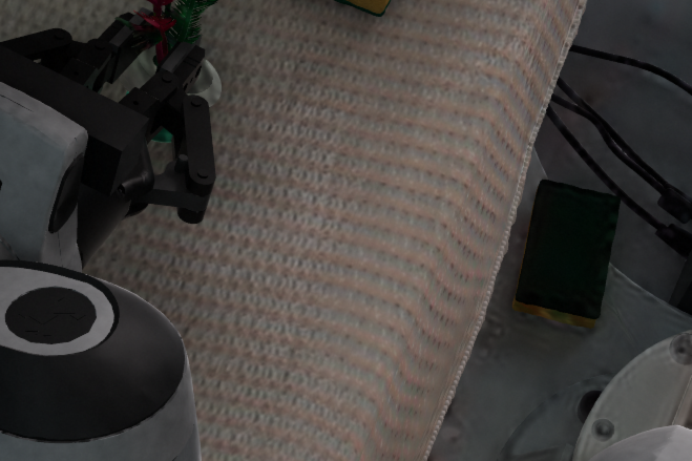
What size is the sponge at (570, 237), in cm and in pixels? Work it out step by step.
Actual size ≈ 10.2 cm
Edge pixels: (554, 320), (581, 188)
Size in the image = √((581 - 554)² + (320 - 188)²) = 135 px
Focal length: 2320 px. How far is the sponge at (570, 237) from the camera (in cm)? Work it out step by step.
Depth = focal length × actual size / size in the image = 2320 × 10.2 / 135 = 175.3 cm
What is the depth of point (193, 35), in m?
1.070
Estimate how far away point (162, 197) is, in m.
1.013
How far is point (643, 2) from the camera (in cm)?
201.7
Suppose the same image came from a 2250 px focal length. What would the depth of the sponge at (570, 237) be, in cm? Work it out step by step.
Depth = focal length × actual size / size in the image = 2250 × 10.2 / 135 = 170.0 cm
